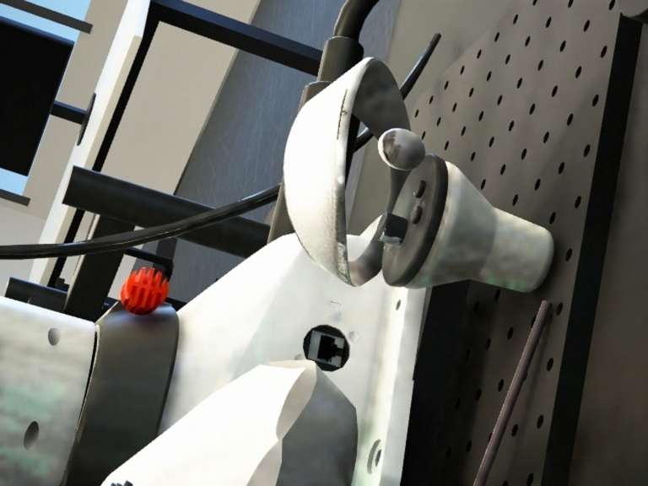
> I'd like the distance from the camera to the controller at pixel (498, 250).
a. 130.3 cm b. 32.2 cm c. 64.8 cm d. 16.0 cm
c
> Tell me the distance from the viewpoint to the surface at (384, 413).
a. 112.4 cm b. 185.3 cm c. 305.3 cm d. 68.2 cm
d
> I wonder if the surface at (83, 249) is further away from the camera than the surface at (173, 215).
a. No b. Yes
a
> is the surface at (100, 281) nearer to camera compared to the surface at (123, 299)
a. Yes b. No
b
